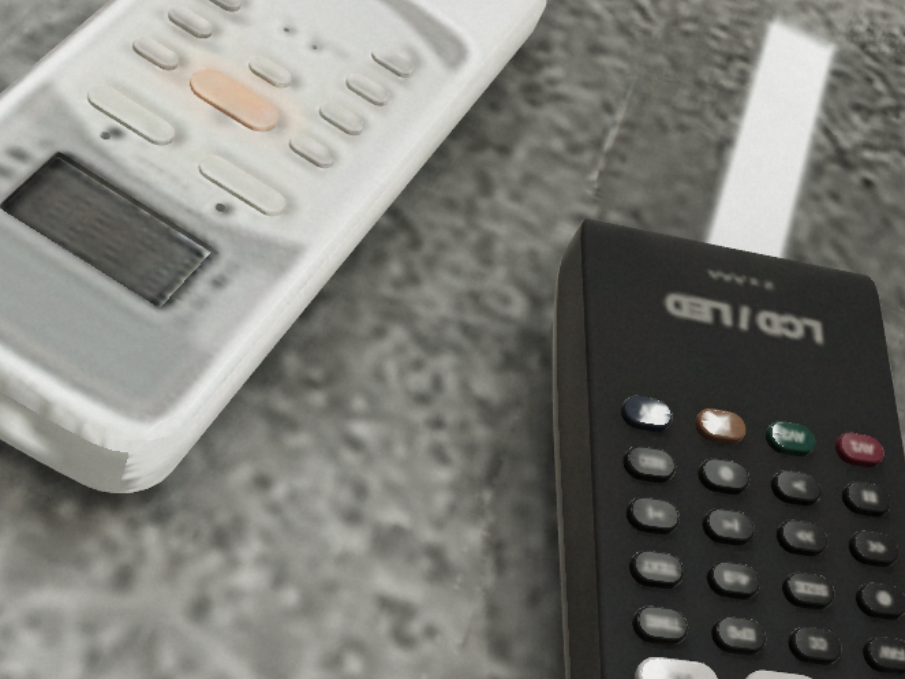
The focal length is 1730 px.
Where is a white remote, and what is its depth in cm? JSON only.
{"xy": [214, 197], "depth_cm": 24.8}
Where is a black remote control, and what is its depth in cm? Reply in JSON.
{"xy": [726, 365], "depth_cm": 25.3}
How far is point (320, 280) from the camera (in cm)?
25.1
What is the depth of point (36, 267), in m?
0.229
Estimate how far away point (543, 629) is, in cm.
24.6
